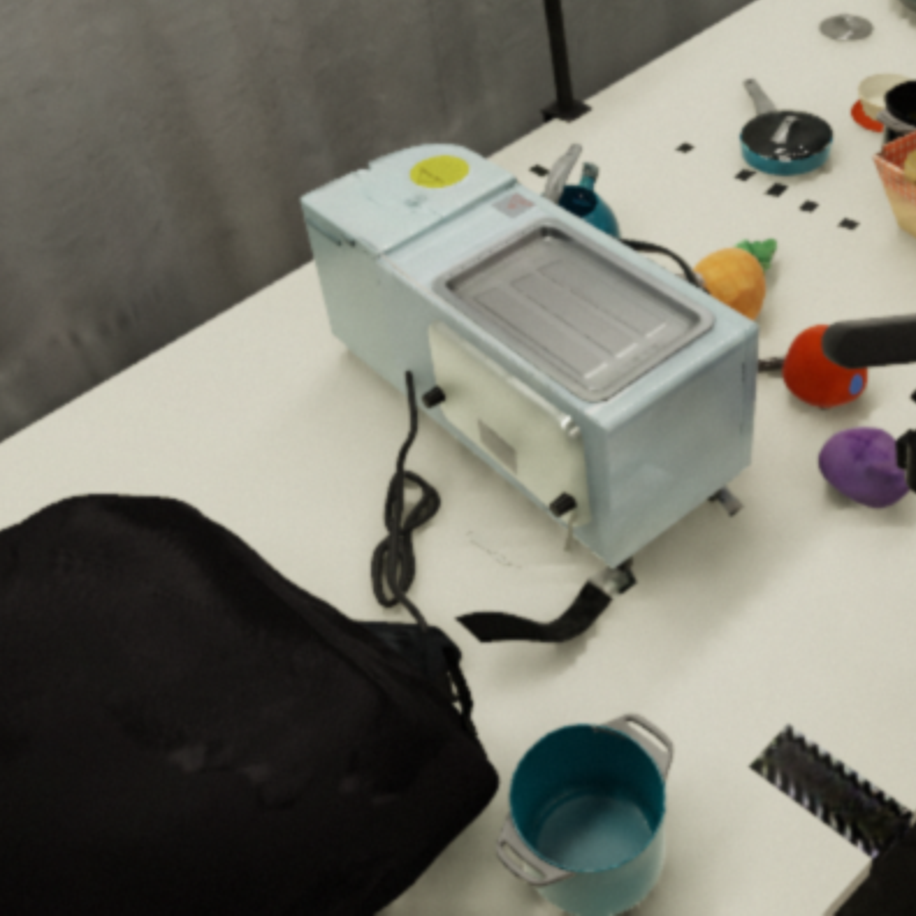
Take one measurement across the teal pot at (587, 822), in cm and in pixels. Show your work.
Actual size ≈ 11.8 cm
Edge pixels: (510, 806), (665, 820)
Size in pixels = √((665 - 510)² + (820 - 806)²) = 156 px
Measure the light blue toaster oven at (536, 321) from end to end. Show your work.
Actual size ≈ 48.0 cm
Edge pixels: (369, 165), (720, 493)
Size in pixels = √((720 - 369)² + (493 - 165)²) = 480 px
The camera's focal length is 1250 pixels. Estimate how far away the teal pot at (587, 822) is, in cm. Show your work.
Distance = focal length × actual size / size in pixels = 1250 × 11.8 / 156 = 94.6 cm
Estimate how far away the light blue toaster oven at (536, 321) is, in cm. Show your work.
Distance = focal length × actual size / size in pixels = 1250 × 48.0 / 480 = 125.0 cm
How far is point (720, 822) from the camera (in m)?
0.949
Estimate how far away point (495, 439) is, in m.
1.126
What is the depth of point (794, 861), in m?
0.921
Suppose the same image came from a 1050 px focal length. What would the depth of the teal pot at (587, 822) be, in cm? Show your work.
Distance = focal length × actual size / size in pixels = 1050 × 11.8 / 156 = 79.4 cm
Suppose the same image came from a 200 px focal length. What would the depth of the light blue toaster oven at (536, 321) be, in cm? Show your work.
Distance = focal length × actual size / size in pixels = 200 × 48.0 / 480 = 20.0 cm
